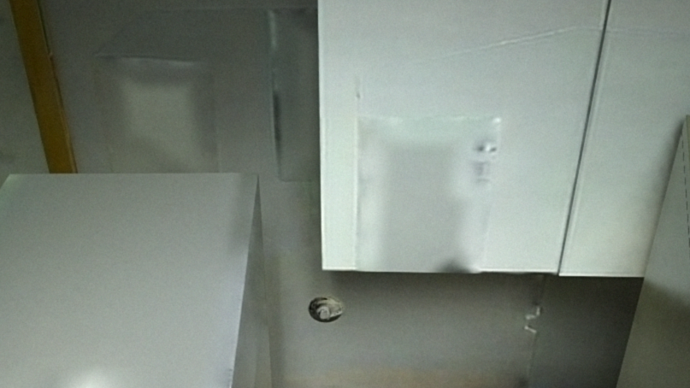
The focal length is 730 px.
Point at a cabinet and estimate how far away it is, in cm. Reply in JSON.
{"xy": [503, 50], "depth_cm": 99.7}
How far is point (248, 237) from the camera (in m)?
0.948
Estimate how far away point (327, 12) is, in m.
0.988
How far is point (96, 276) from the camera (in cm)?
89.5
